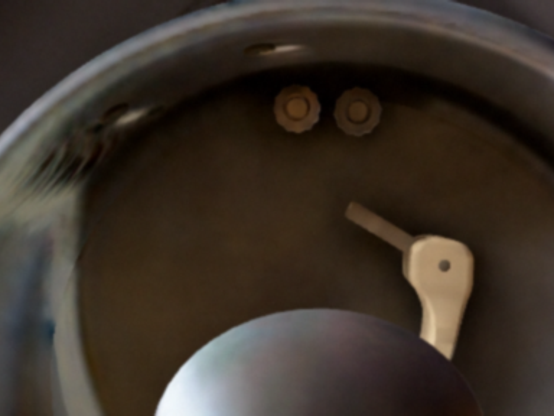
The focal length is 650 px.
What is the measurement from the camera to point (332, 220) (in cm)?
14.6

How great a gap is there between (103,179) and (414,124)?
0.235ft

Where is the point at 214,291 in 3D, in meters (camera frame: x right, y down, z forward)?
(-0.014, 0.019, 0.149)

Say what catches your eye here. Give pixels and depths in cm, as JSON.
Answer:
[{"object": "brown scalloped knob", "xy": [357, 109], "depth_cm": 13.7}, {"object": "cream lever", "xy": [439, 295], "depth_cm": 13.0}]

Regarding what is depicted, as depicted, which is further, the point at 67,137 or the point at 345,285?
the point at 345,285

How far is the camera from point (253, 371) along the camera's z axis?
8.0cm

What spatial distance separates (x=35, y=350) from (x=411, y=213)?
0.092 meters

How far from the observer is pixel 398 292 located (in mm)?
146

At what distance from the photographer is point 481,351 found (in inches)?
5.70

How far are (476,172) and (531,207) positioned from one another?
0.014m

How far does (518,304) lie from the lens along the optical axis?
0.472ft

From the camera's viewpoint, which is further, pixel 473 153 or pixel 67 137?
pixel 473 153

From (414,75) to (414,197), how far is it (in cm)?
2.7

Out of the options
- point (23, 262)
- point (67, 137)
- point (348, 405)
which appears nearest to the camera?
point (348, 405)

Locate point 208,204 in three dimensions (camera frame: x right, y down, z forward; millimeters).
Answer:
(-16, -1, 148)

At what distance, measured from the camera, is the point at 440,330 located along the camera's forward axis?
130mm

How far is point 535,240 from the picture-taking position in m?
0.143

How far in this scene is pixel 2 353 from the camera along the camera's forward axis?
14.3cm
